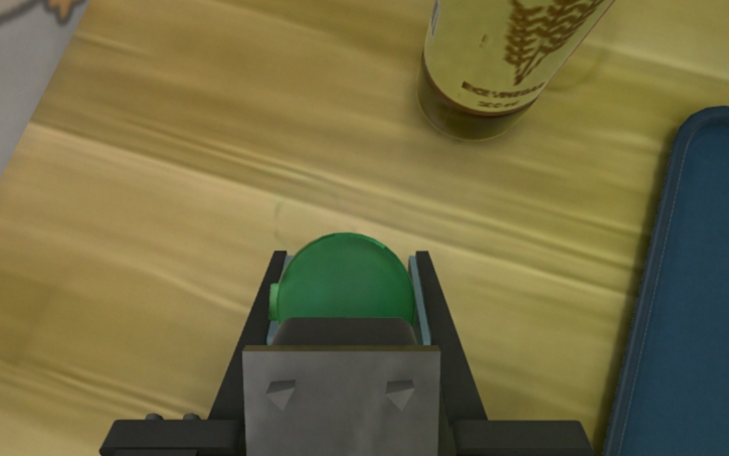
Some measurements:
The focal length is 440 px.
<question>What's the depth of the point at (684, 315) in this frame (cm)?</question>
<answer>21.8</answer>
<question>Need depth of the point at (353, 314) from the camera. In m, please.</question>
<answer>0.108</answer>
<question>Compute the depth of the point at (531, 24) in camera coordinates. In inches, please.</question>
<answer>5.6</answer>
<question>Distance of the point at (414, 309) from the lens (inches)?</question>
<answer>4.3</answer>
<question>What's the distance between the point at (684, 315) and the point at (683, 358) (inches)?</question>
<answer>0.8</answer>
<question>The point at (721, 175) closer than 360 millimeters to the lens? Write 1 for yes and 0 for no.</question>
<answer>1</answer>
